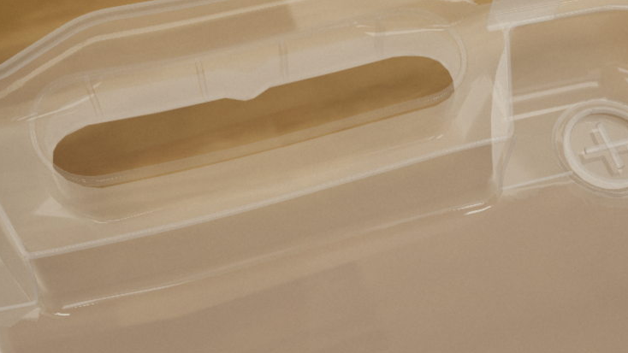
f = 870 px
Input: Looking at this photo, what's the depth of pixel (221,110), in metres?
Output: 0.264
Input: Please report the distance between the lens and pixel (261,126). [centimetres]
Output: 26.3
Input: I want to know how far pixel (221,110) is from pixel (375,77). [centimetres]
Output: 5.0
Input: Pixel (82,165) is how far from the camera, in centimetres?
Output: 25.2
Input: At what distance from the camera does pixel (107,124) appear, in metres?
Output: 0.259
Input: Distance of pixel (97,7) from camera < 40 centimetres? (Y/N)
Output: Y
